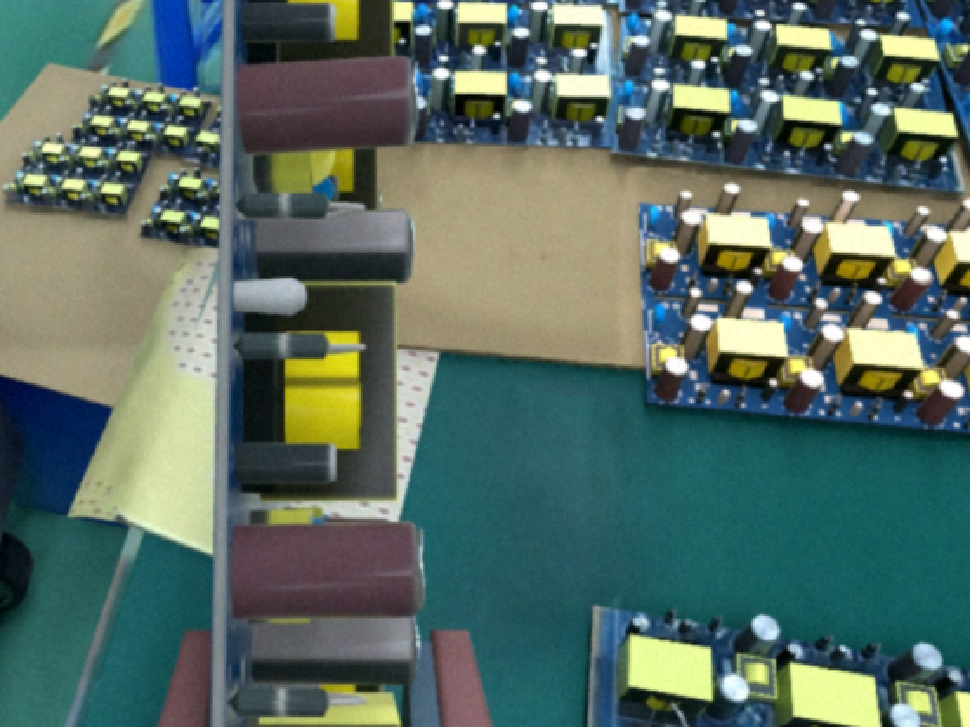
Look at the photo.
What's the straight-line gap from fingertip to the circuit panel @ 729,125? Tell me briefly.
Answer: The circuit panel @ 729,125 lies roughly 349mm from the fingertips.
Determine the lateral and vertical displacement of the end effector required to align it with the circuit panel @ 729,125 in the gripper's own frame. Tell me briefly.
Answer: Go 159mm right and 22mm down.
